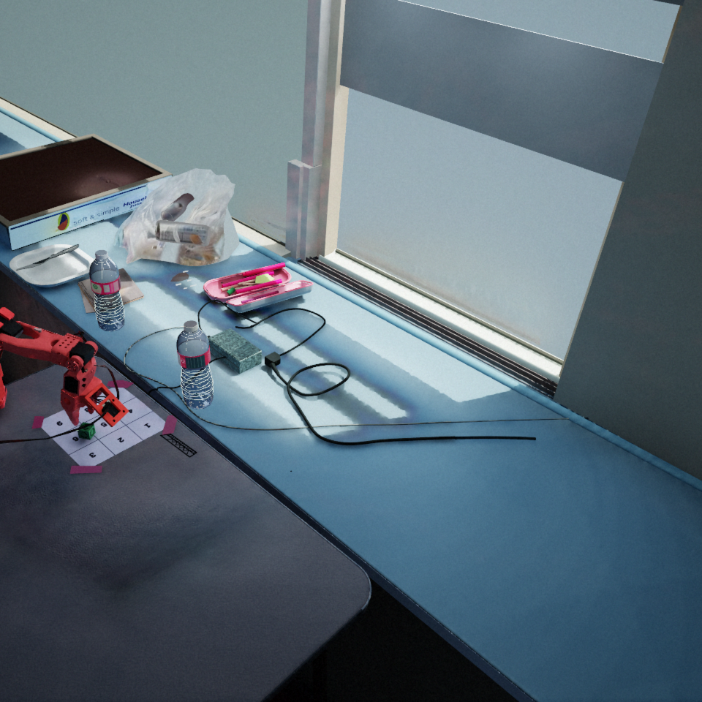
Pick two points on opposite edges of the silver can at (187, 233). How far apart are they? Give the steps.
Real size ≈ 15.1 cm
Edge pixels: (155, 229), (210, 236)
Size in pixels = √((210 − 155)² + (236 − 229)²) = 55 px
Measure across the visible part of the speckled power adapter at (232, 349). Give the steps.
Real size ≈ 12.6 cm
Edge pixels: (214, 335), (255, 366)
Size in pixels = √((255 − 214)² + (366 − 335)²) = 51 px
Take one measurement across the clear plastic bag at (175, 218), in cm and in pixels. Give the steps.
Real size ≈ 31.1 cm
Edge pixels: (122, 222), (230, 214)
Size in pixels = √((230 − 122)² + (222 − 214)²) = 108 px
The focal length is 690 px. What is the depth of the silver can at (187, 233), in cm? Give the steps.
Distance from the camera = focal length × real size / size in pixels = 690 × 15.1 / 55 = 189.4 cm
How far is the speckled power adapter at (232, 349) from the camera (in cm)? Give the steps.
Distance from the camera = focal length × real size / size in pixels = 690 × 12.6 / 51 = 170.5 cm
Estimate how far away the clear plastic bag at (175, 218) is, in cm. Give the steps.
Distance from the camera = focal length × real size / size in pixels = 690 × 31.1 / 108 = 198.7 cm
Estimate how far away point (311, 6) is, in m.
1.65
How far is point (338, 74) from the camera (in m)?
1.72
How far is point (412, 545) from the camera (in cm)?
121.0
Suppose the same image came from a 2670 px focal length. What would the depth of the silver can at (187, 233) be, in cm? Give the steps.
Distance from the camera = focal length × real size / size in pixels = 2670 × 15.1 / 55 = 733.0 cm
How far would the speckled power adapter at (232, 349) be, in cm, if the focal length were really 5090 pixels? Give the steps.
Distance from the camera = focal length × real size / size in pixels = 5090 × 12.6 / 51 = 1257.5 cm
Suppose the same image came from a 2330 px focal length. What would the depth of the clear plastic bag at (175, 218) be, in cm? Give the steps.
Distance from the camera = focal length × real size / size in pixels = 2330 × 31.1 / 108 = 671.0 cm
